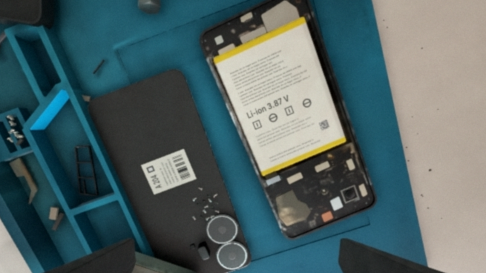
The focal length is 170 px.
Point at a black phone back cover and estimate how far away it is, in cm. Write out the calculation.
Location: (169, 150)
Edges: (128, 198), (218, 164)
Span in pixels = sqrt((218 - 128)^2 + (198 - 164)^2) = 96 px
Real span: about 7.3 cm
Distance from the camera = focal length * real span / span in pixels = 170 * 7.3 / 96 = 12.9 cm
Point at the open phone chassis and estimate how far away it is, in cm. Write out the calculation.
Location: (315, 199)
Edges: (248, 8), (336, 222)
Span in pixels = sqrt((336 - 248)^2 + (222 - 8)^2) = 231 px
Real span: about 16.5 cm
Distance from the camera = focal length * real span / span in pixels = 170 * 16.5 / 231 = 12.1 cm
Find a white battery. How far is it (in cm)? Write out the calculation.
Location: (283, 72)
Edges: (257, 37), (308, 157)
Span in pixels = sqrt((308 - 257)^2 + (157 - 37)^2) = 130 px
Real span: about 8.9 cm
Distance from the camera = focal length * real span / span in pixels = 170 * 8.9 / 130 = 11.6 cm
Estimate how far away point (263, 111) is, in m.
0.116
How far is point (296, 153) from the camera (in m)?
0.120
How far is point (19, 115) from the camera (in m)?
0.117
